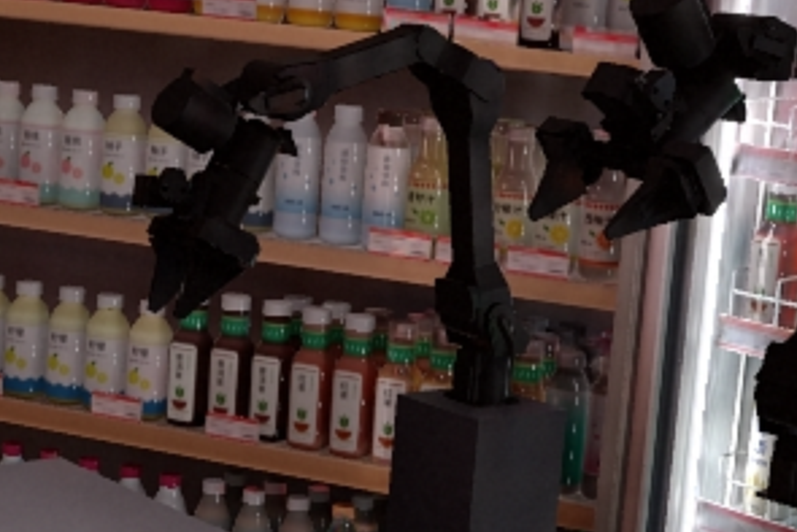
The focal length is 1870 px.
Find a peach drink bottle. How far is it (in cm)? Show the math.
Pixel: (90, 133)
Edge pixels: (77, 210), (85, 89)
Size in the image = √((85 - 77)² + (210 - 89)²) = 121 px
Actual size ≈ 18.3 cm
Distance = focal length · actual size / size in the image = 1870 · 18.3 / 121 = 282.8 cm
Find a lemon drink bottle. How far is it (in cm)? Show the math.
Pixel: (114, 349)
Edge pixels: (104, 391), (110, 294)
Size in the image = √((110 - 104)² + (391 - 294)²) = 97 px
Actual size ≈ 14.7 cm
Distance = focal length · actual size / size in the image = 1870 · 14.7 / 97 = 283.4 cm
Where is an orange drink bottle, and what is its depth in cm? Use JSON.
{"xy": [363, 17], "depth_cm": 265.0}
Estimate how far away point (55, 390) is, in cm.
289.0
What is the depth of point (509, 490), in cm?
211.8
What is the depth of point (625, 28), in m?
2.511
